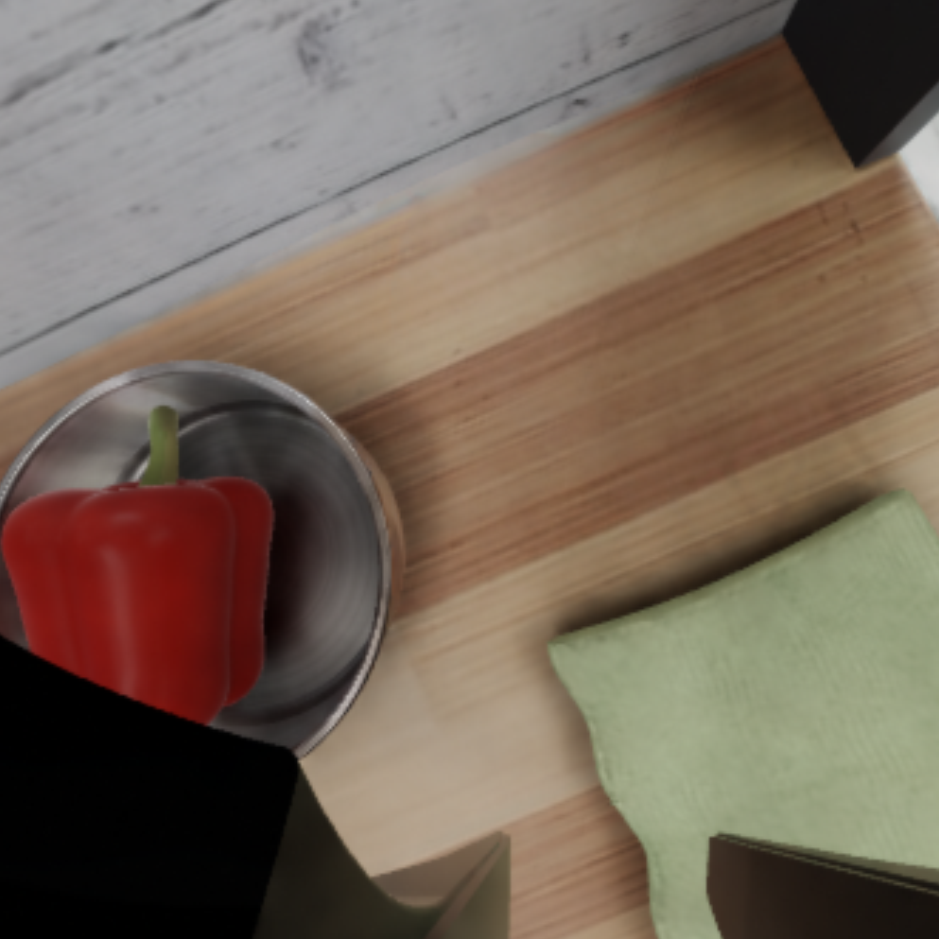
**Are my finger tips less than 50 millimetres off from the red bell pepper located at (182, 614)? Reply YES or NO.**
NO.

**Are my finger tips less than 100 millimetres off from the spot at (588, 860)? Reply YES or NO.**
YES.

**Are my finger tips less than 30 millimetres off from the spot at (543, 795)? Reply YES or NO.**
NO.

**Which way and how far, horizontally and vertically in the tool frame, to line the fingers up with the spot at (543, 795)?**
Left: 10 millimetres, down: 27 millimetres.

